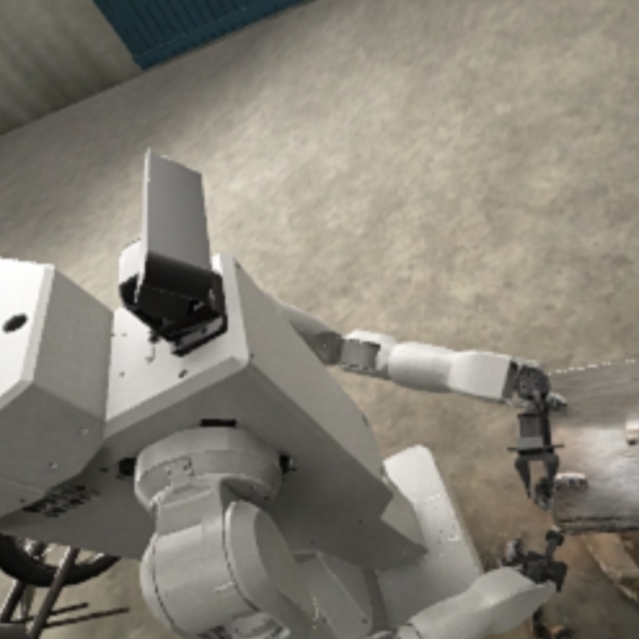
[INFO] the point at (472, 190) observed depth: 2283 millimetres.
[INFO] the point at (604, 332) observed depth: 1390 millimetres.
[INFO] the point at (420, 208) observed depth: 2386 millimetres.
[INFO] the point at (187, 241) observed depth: 386 millimetres.
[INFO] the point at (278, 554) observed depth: 416 millimetres.
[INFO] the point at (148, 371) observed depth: 464 millimetres.
